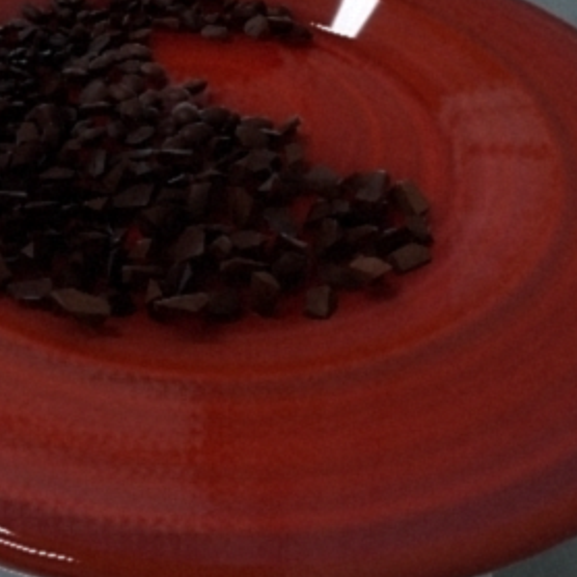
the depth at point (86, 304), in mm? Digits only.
102
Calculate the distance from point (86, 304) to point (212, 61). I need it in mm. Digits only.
121
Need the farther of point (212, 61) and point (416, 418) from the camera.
point (212, 61)
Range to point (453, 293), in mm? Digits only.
126
